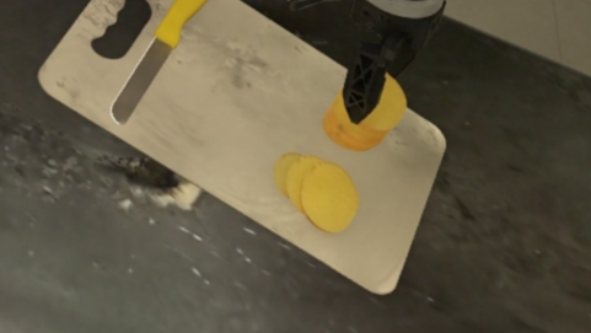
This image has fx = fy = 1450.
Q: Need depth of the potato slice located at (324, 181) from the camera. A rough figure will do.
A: 112 cm
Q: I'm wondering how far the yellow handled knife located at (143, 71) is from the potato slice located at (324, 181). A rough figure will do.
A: 16 cm
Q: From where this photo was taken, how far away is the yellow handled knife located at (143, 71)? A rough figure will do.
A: 111 cm
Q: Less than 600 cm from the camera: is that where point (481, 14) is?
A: Yes
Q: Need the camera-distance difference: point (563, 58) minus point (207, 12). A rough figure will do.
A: 173 cm
